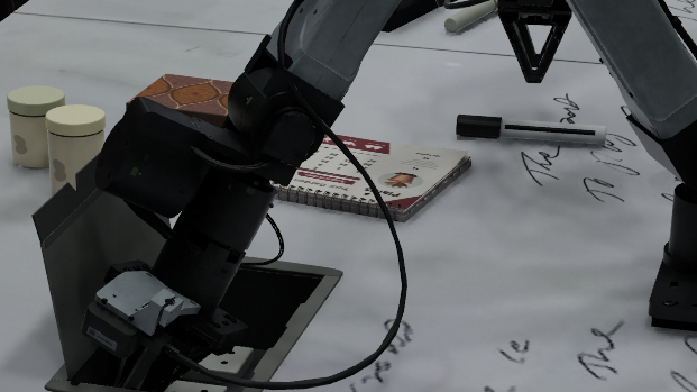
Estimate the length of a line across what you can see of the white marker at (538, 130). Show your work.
Real size ≈ 13.9 cm
Edge pixels: (455, 125), (605, 135)
Size in the image = √((605 − 455)² + (135 − 125)²) = 150 px
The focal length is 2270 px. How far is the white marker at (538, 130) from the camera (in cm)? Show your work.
Distance = focal length × real size ÷ size in the image = 2270 × 13.9 ÷ 150 = 210.4 cm
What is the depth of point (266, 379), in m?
1.659
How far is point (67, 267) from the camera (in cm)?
165.8
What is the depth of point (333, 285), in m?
1.812
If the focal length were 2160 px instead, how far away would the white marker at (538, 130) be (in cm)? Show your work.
Distance = focal length × real size ÷ size in the image = 2160 × 13.9 ÷ 150 = 200.2 cm
